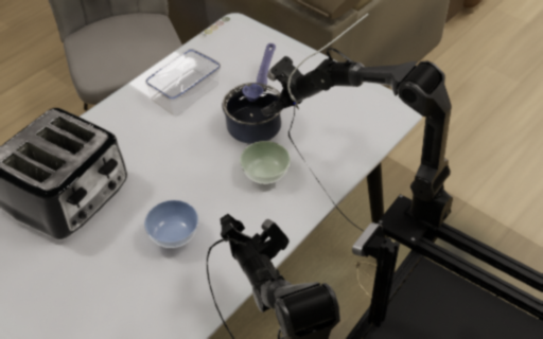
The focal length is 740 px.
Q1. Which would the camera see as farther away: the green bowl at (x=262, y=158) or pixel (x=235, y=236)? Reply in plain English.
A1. Probably the green bowl at (x=262, y=158).

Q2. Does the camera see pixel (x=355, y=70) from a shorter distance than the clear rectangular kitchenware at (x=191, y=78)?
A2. Yes

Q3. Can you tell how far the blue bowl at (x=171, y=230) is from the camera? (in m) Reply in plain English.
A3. 1.84 m.

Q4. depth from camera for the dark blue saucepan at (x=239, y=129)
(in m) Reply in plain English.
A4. Its depth is about 2.00 m.

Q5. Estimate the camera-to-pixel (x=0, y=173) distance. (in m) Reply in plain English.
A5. It's about 1.76 m away.

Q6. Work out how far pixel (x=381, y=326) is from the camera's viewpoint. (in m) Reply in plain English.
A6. Around 1.72 m.

